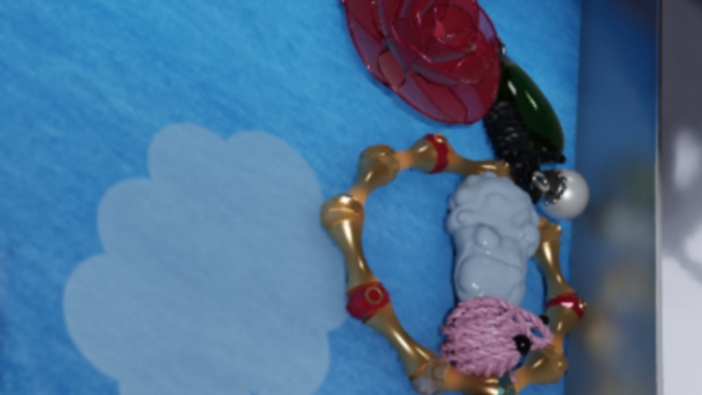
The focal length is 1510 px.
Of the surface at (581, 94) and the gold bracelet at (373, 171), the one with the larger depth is the surface at (581, 94).
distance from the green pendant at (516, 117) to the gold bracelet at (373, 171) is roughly 5.6 cm
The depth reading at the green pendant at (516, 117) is 38.4 cm.
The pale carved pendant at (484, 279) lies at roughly 34.4 cm from the camera.
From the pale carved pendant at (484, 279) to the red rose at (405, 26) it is 6.7 cm.
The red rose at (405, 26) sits 36.8 cm from the camera.
